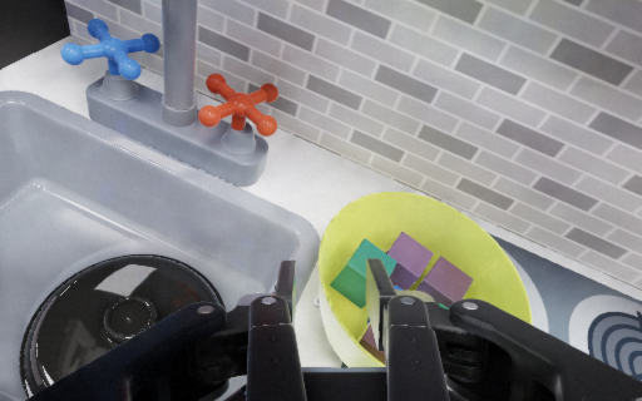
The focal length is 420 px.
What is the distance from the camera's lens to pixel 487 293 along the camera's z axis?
0.835ft

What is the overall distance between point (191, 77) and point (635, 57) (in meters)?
0.258

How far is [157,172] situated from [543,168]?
10.56 inches

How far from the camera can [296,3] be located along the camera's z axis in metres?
0.273

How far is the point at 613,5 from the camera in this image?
0.217 meters

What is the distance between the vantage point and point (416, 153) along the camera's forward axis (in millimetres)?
318

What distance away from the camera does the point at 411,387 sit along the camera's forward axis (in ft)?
0.272

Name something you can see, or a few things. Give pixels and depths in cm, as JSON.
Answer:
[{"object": "blue tap", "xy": [113, 54], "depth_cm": 26.4}]

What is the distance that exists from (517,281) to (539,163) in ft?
0.316

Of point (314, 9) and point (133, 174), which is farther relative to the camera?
point (133, 174)

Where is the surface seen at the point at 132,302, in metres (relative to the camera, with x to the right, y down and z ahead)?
(-0.119, 0.065, 0.262)

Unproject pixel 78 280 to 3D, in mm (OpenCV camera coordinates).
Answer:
(-161, 53, 275)

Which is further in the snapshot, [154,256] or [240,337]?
[154,256]

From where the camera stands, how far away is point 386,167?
33.6 cm

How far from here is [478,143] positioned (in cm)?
29.5

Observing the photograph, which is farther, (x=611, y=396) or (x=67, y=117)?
(x=67, y=117)

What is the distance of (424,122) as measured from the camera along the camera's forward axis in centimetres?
29.8

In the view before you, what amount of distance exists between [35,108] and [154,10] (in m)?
0.111
